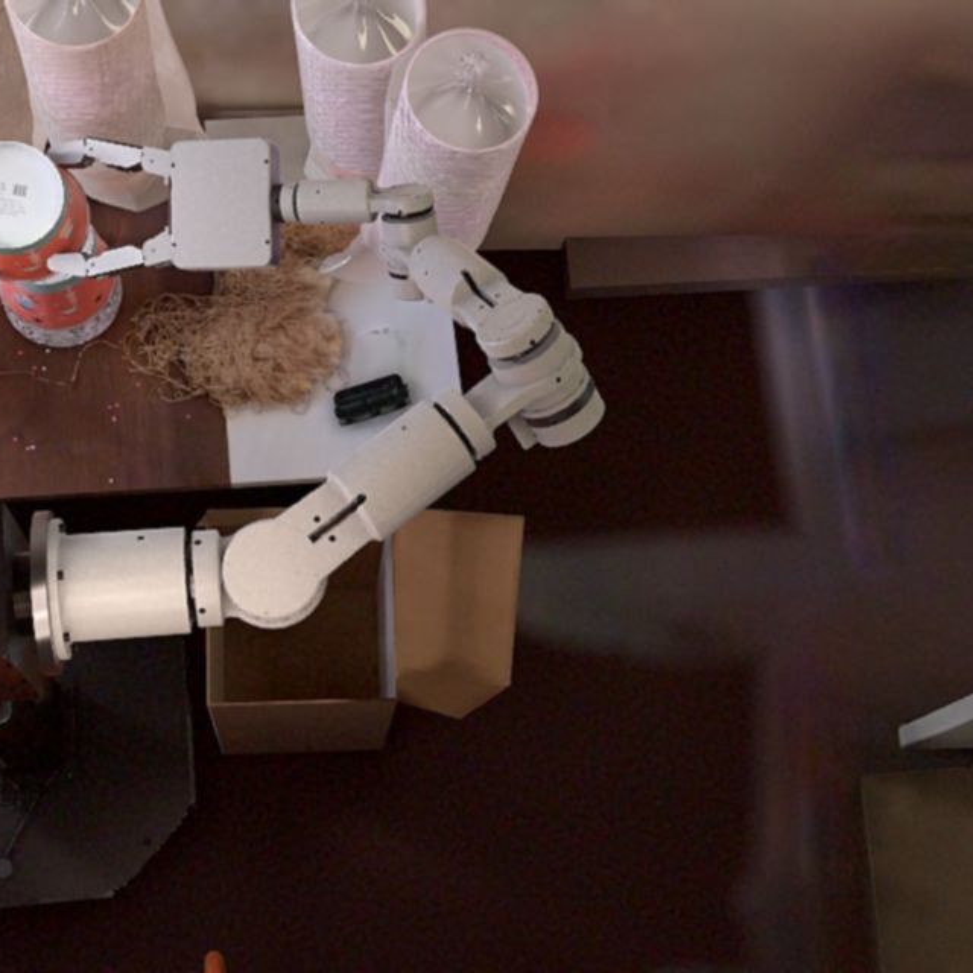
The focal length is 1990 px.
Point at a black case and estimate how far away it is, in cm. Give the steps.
Pixel: (358, 409)
Edge pixels: (334, 411), (408, 388)
Size in the image = sqrt((408 - 334)**2 + (411 - 388)**2) = 77 px
True size ~ 11.2 cm
Distance from the camera = focal length * true size / size in the image = 1990 * 11.2 / 77 = 289.5 cm
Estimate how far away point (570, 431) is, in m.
2.156
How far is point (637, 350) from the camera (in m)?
3.615
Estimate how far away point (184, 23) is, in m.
2.734
